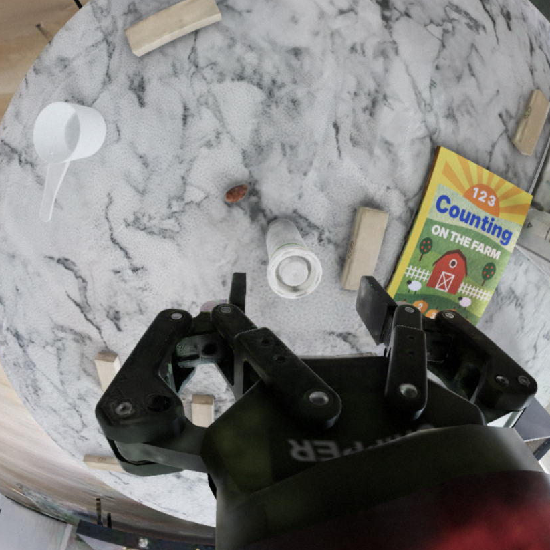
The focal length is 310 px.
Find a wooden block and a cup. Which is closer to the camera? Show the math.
Wooden block: at (375, 218), depth ≈ 25.1 cm
Cup: at (85, 137), depth ≈ 19.4 cm
Compare the depths: 19.4 < 25.1
Closer: cup
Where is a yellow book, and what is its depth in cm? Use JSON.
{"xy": [457, 270], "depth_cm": 27.8}
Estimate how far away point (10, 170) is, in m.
0.232
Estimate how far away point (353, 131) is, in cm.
23.7
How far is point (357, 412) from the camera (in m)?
0.074
